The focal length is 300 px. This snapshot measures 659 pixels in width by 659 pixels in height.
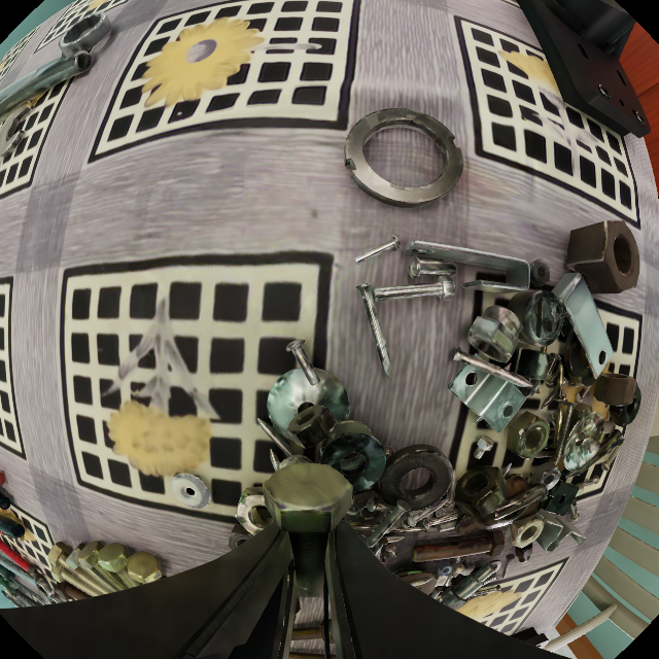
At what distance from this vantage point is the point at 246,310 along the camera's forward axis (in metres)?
0.11

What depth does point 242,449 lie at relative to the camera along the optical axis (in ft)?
0.38

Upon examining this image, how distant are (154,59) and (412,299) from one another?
19.2cm

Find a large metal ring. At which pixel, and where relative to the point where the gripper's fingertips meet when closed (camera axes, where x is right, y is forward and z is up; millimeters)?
[419, 124], offset (42, 31, 141)

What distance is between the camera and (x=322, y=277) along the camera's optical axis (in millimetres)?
109

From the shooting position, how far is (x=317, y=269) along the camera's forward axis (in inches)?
4.28

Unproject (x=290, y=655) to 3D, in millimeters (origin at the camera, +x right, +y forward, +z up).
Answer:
(-26, 114, -219)

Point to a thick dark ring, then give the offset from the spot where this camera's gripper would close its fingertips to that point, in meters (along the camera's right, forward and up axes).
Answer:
(439,489), offset (0.052, 0.040, -0.010)

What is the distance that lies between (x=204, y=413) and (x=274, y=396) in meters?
0.03

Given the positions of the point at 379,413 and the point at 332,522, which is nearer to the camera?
the point at 332,522

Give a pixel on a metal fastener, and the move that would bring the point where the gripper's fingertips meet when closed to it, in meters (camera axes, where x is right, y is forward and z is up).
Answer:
(373, 539), offset (0.024, 0.034, -0.029)

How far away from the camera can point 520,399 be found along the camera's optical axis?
0.10 m

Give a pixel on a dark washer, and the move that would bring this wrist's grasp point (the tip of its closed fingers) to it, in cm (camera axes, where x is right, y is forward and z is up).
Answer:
[375, 450], offset (2.3, 3.8, 1.2)

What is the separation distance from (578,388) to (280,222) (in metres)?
0.16

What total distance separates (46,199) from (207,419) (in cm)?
15.7

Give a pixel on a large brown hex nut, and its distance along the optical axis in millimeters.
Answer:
(602,247), 84 millimeters

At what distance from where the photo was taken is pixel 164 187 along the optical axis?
106 mm

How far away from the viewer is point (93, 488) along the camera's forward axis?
0.11m

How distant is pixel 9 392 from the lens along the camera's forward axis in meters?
0.11

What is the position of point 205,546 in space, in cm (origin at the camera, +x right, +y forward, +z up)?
(-6.4, 11.6, -11.1)

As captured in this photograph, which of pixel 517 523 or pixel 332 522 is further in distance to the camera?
pixel 517 523
